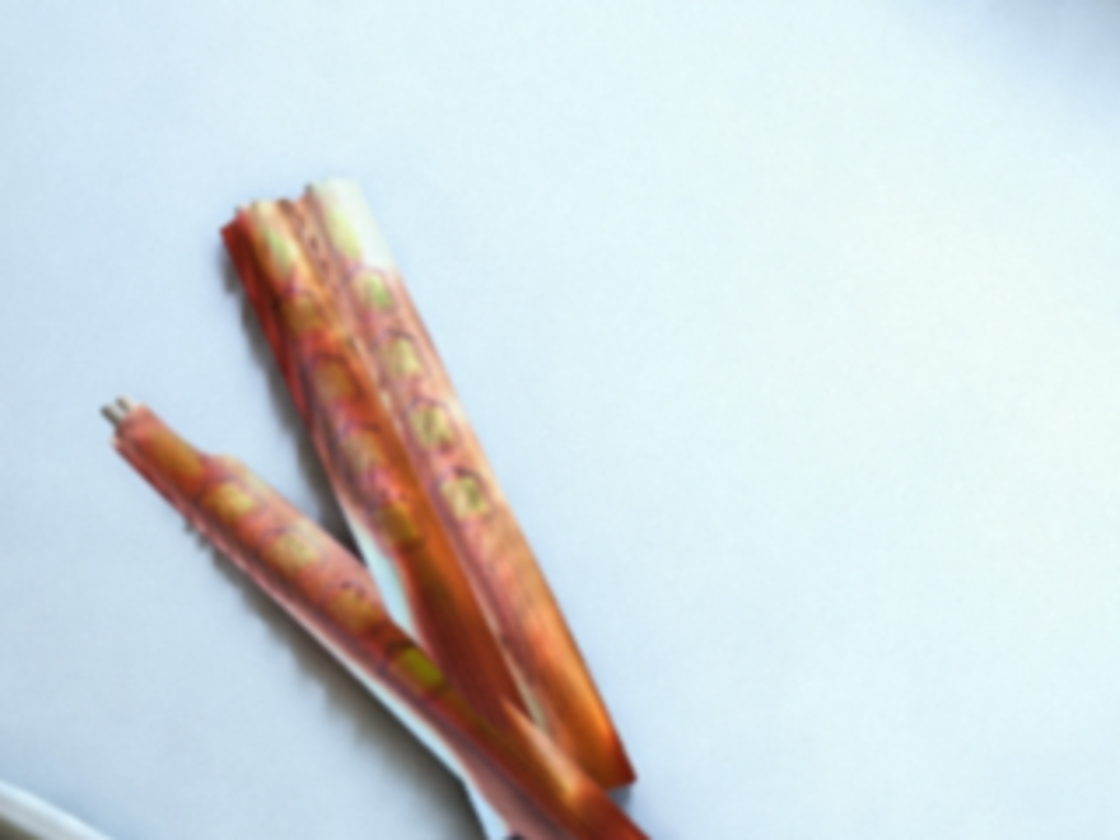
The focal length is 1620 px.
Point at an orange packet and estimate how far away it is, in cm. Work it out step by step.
Position in the image: (344, 229)
Opposite edges: (430, 502), (493, 472)
Apparent size = √((493 - 430)² + (502 - 472)²) = 70 px
Real size ≈ 2.1 cm
Distance = focal length · real size / apparent size = 1620 · 2.1 / 70 = 48.6 cm
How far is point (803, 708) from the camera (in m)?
0.46
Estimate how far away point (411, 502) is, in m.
0.47
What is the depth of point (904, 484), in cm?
49.5
